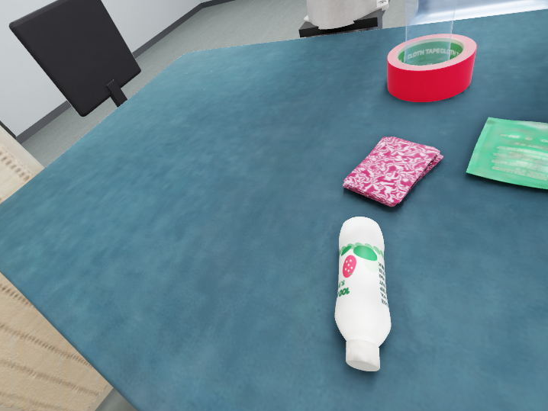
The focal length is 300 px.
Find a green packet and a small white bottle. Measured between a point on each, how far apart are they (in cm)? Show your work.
Green packet: at (530, 157), depth ≈ 28.0 cm
Small white bottle: at (362, 265), depth ≈ 23.1 cm
Difference across the image ≈ 19.8 cm
Depth difference = 28.0 - 23.1 = 4.9 cm
Straight-line distance = √(difference across the image² + depth difference²) = √(19.8² + 4.9²) = 20.4 cm
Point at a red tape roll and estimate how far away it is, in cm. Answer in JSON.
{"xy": [411, 86], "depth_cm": 39.0}
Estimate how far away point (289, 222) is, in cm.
32.8
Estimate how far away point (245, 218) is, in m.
0.353
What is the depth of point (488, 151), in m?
0.302
